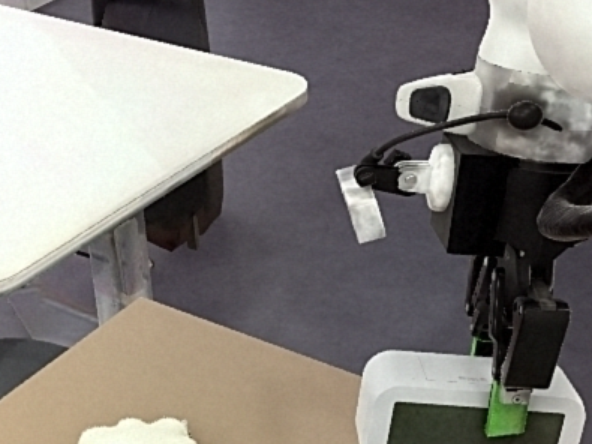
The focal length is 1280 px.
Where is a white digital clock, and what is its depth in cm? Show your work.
Location: (400, 420)
Edges: (356, 410), (582, 426)
Size in pixels = sqrt((582 - 356)**2 + (426 - 410)**2) = 227 px
True size ~ 14.0 cm
Distance from the camera = focal length * true size / size in pixels = 1280 * 14.0 / 227 = 78.9 cm
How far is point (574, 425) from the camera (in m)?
0.799
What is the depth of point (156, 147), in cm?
151.2
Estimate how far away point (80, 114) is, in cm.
161.0
